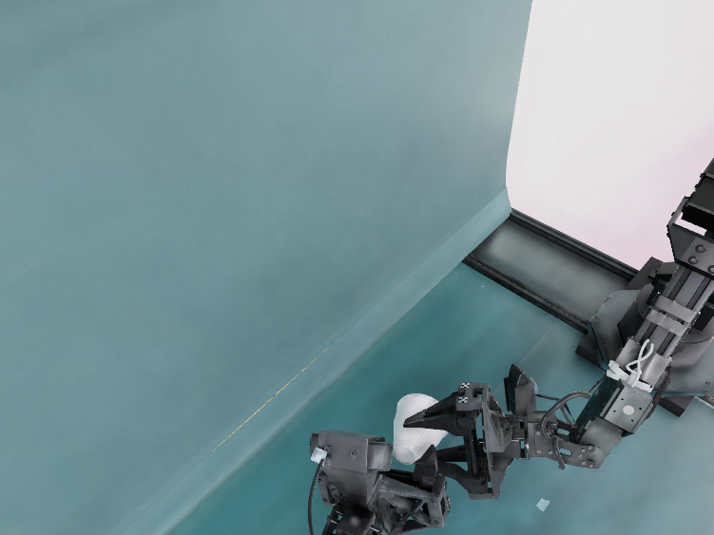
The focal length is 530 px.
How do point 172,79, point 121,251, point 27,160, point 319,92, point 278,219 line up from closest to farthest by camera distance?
point 27,160
point 172,79
point 121,251
point 319,92
point 278,219

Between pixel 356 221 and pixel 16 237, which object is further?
pixel 356 221

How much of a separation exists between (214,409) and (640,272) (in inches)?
32.19

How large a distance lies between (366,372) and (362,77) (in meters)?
0.519

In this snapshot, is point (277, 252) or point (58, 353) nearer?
point (58, 353)

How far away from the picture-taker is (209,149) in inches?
21.41

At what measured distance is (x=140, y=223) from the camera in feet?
1.728

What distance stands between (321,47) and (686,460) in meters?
0.797

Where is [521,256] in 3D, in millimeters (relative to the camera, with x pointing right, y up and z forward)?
(344, 24, 1113)

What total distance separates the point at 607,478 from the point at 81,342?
2.468ft

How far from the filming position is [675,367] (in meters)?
0.865

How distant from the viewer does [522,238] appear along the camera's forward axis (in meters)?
1.146

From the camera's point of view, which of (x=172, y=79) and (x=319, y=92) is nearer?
(x=172, y=79)

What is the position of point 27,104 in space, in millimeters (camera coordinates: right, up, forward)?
(-249, 123, 401)

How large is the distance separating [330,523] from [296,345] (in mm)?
343

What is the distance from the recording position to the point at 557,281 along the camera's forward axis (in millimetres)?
1061

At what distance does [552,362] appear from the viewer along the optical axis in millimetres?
941

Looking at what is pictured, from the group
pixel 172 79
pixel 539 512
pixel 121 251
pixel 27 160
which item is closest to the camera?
pixel 27 160

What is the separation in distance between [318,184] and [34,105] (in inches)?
13.81

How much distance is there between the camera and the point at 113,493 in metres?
0.699

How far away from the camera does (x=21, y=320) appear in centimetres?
48.5

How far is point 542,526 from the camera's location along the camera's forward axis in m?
0.767

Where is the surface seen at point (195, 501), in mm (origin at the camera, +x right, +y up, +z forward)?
(-246, -356, 806)
